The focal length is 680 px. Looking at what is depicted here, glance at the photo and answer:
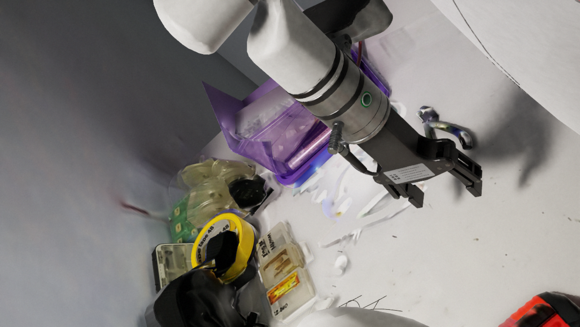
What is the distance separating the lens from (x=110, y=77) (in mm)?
1358

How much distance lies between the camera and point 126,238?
1007 mm

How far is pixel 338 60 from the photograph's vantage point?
1.846 feet

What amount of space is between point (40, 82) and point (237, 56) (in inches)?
42.76

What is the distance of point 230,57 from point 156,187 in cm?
103.9

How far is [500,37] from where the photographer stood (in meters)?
0.307

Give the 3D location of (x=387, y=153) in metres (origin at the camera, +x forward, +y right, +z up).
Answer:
(0.647, 0.093, 0.009)

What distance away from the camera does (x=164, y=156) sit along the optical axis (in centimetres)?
130.6

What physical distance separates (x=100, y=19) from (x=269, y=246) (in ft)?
2.794

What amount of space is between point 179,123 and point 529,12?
127.4 centimetres

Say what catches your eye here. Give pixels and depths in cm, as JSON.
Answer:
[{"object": "black container", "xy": [209, 306], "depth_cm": 83.0}, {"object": "slender pinkish cylinder", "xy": [308, 149], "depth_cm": 95.3}, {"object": "black disc", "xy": [249, 199], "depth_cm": 95.7}]

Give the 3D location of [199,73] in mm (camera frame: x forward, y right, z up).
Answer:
(1836, -246, 244)

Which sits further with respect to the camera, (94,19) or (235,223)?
(94,19)

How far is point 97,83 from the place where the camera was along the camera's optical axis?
129.1cm

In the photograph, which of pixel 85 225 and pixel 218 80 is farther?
pixel 218 80

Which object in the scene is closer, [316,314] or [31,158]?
[316,314]

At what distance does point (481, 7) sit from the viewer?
0.285 meters

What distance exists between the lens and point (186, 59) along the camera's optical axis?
1.836 meters
